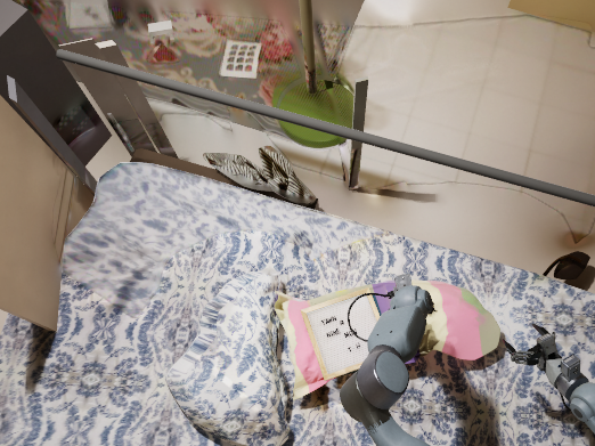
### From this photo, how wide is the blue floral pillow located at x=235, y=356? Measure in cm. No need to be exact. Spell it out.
thirty-two centimetres

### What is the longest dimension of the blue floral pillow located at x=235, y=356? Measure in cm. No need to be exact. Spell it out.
forty-eight centimetres

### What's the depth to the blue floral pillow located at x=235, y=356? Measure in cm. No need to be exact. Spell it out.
one hundred fifty-six centimetres

